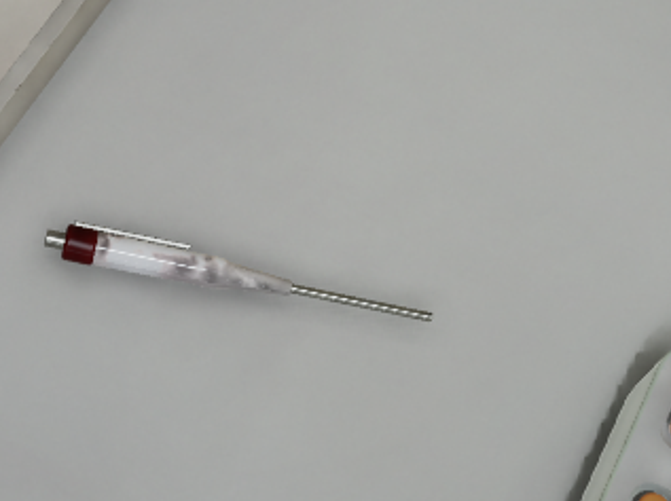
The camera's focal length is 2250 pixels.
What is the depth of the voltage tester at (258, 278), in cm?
71.6
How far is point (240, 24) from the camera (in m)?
0.78
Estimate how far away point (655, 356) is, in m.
0.73
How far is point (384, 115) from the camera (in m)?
0.77
